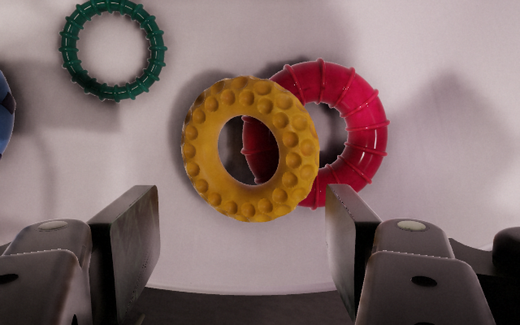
The gripper's remaining advance to be level with the thin green ring at (94, 88) is 13.1 cm.
In the wrist camera image, the vertical offset of the thin green ring at (94, 88) from the gripper's pointing line is 3.9 cm up.
The lateral shift required before the jaws line up with the thin green ring at (94, 88) is 9.5 cm left.
